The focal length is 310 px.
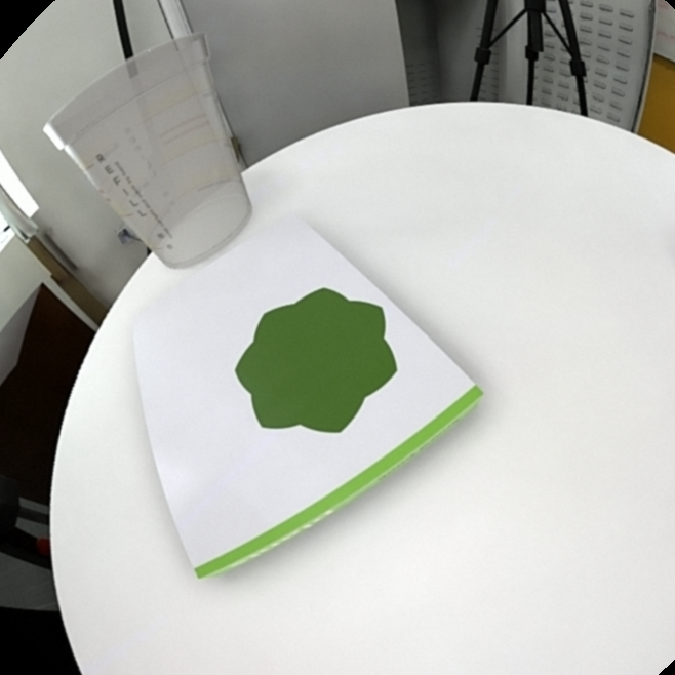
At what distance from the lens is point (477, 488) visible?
7.2cm

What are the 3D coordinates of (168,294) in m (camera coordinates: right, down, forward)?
(-0.081, -0.020, 0.133)

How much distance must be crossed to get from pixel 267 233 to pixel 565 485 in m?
0.153

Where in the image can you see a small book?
(359, 388)

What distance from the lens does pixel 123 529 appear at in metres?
0.085

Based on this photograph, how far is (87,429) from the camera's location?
11.6cm

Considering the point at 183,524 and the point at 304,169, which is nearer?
the point at 183,524

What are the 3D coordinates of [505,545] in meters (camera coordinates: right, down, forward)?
(0.043, 0.056, 0.061)

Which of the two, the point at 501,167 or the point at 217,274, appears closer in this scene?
the point at 217,274

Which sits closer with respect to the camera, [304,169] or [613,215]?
[613,215]

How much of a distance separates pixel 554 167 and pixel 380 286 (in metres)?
0.154

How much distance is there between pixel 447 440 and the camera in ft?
0.269

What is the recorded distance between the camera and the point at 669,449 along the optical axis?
5.5cm

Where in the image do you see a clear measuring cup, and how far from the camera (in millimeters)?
(172,184), 117 millimeters

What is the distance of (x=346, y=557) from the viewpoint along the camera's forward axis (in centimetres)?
7.0

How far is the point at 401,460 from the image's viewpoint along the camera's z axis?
0.240 ft

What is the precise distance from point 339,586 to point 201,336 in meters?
0.097

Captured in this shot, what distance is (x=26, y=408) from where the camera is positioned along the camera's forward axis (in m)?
0.556

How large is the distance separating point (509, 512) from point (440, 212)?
0.130m
